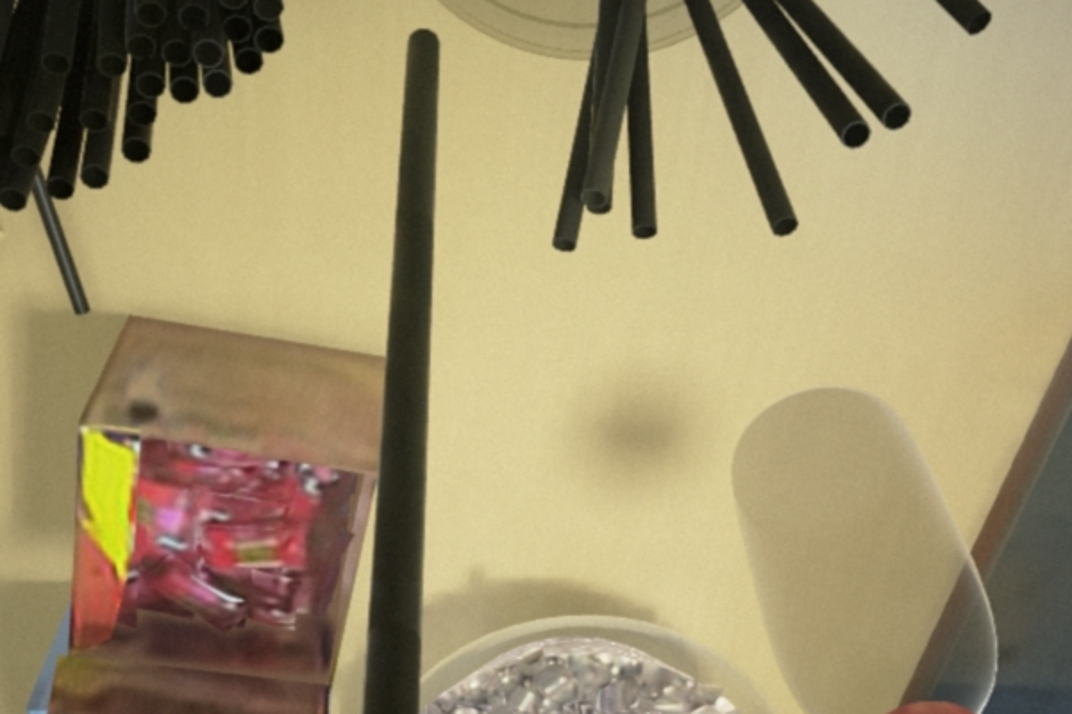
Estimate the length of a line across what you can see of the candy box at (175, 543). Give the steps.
True span: about 10.2 cm
Opposite edges: (75, 527), (357, 574)
Span in pixels = sqrt((357 - 75)^2 + (574 - 527)^2) = 286 px
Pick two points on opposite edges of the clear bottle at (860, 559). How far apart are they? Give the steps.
True span: about 6.9 cm
Opposite edges: (755, 591), (960, 531)
Span in pixels = sqrt((960 - 755)^2 + (591 - 531)^2) = 214 px
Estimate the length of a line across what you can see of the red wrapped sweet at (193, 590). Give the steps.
True span: about 3.8 cm
Opposite edges: (157, 567), (239, 621)
Span in pixels = sqrt((239 - 157)^2 + (621 - 567)^2) = 98 px
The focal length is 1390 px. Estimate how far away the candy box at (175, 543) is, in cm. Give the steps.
Distance from the camera = focal length * true span / span in pixels = 1390 * 10.2 / 286 = 49.6 cm
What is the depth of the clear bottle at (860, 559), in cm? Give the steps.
Distance from the camera = focal length * true span / span in pixels = 1390 * 6.9 / 214 = 44.8 cm
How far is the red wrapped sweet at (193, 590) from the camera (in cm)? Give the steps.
Distance from the camera = focal length * true span / span in pixels = 1390 * 3.8 / 98 = 53.9 cm
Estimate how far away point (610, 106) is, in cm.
30.8
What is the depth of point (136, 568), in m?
0.511
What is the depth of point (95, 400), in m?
0.465
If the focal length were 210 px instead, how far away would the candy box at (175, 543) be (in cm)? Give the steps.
Distance from the camera = focal length * true span / span in pixels = 210 * 10.2 / 286 = 7.5 cm
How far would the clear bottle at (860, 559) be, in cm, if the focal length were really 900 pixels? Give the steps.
Distance from the camera = focal length * true span / span in pixels = 900 * 6.9 / 214 = 29.0 cm
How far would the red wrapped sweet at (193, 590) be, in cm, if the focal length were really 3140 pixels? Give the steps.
Distance from the camera = focal length * true span / span in pixels = 3140 * 3.8 / 98 = 121.8 cm
